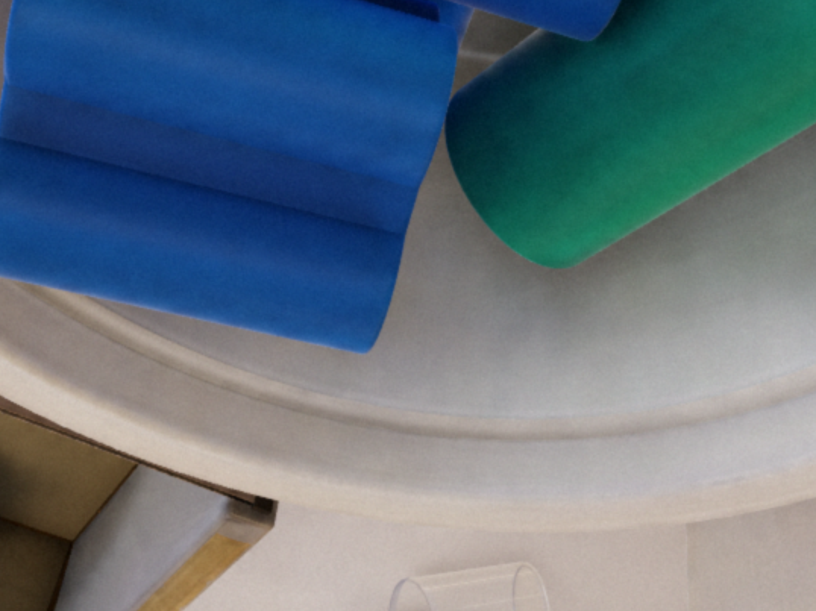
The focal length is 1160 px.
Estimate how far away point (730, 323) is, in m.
0.154
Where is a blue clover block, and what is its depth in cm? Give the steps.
Pixel: (293, 88)
Edge pixels: (4, 80), (427, 171)
Span in pixels = sqrt((427 - 4)**2 + (171 - 80)**2) = 433 px
True span ~ 3.9 cm
Depth = focal length * true span / span in pixels = 1160 * 3.9 / 433 = 10.4 cm
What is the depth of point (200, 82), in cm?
10.5
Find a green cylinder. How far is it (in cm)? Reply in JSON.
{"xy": [730, 18], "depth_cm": 12.6}
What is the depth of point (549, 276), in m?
0.168
